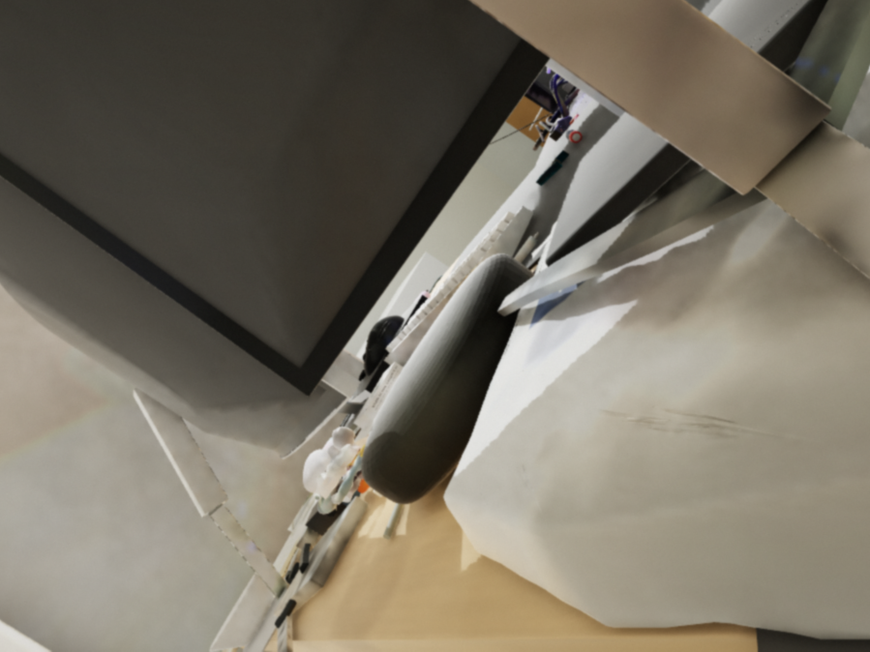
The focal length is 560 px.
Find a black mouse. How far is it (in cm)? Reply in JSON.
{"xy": [373, 351], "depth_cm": 101.5}
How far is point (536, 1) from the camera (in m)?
0.134
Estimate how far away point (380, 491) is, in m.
0.388
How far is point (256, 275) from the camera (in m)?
0.308
